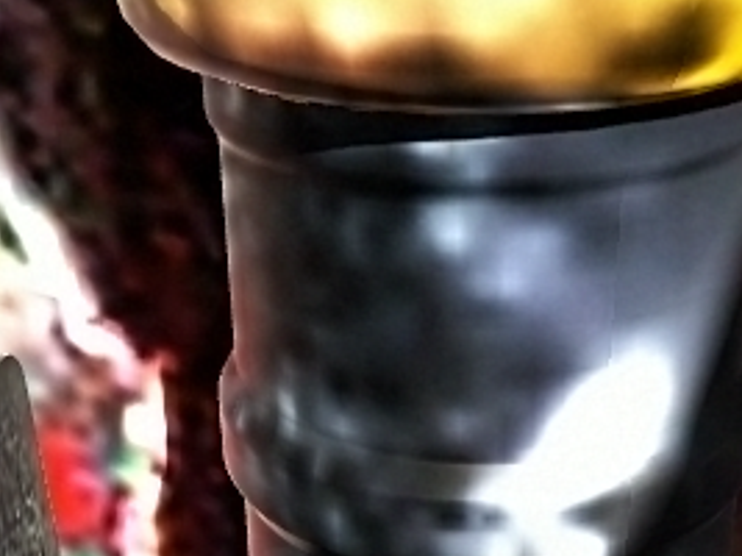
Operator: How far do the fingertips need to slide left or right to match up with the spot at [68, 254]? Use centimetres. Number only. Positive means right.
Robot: -3.8
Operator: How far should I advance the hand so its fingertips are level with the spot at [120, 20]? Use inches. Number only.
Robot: 1.2
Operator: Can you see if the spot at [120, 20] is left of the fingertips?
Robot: Yes.
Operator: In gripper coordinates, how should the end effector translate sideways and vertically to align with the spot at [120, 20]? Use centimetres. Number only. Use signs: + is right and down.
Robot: [-3.1, -2.0]
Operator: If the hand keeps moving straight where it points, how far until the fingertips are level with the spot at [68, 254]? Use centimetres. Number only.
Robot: 2.6
